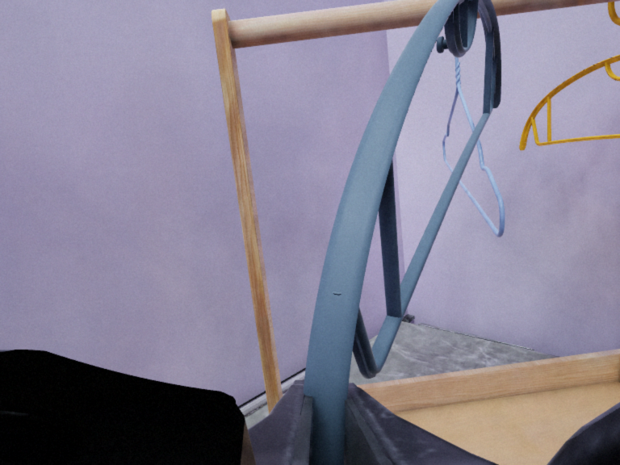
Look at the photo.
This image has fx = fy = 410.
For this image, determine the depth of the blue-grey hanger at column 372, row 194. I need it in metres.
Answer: 0.105
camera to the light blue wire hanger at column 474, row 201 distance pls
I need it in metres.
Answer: 0.412
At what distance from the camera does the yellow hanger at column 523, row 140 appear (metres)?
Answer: 0.671
